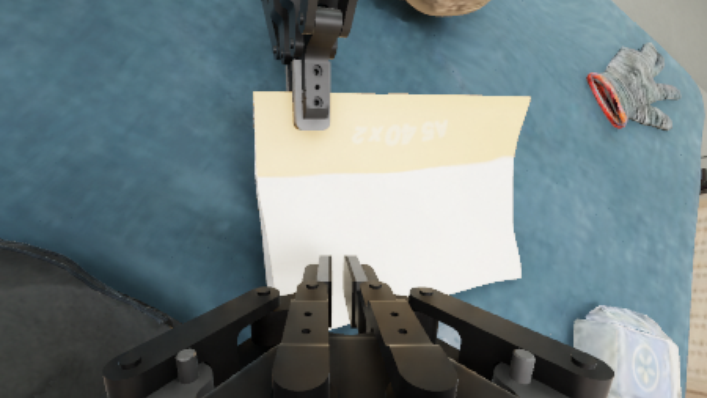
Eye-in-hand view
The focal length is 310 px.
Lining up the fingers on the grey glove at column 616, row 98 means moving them 340 mm right and 122 mm up.
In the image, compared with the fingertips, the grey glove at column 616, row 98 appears higher.
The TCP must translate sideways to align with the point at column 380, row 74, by 46 mm right.
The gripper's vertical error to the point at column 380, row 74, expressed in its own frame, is 130 mm up.
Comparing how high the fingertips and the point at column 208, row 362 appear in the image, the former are higher.
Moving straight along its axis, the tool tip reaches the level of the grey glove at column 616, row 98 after 247 mm.
